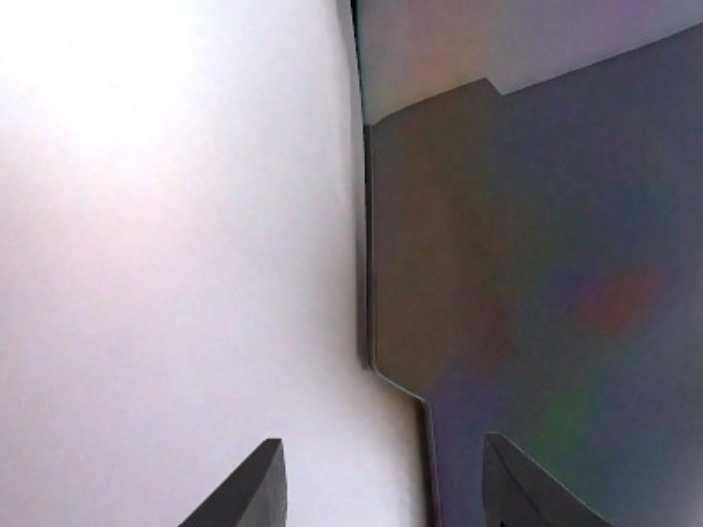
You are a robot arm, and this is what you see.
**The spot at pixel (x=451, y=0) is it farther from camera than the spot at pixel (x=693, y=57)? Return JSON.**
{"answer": false}

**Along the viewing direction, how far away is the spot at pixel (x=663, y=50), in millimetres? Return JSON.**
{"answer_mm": 179}

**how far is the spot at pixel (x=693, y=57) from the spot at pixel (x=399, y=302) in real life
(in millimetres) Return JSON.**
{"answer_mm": 121}

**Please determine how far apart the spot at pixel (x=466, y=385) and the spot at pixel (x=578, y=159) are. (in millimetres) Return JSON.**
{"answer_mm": 84}

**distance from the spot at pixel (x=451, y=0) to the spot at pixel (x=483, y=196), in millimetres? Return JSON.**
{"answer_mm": 60}

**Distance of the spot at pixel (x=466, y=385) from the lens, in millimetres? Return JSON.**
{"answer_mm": 208}

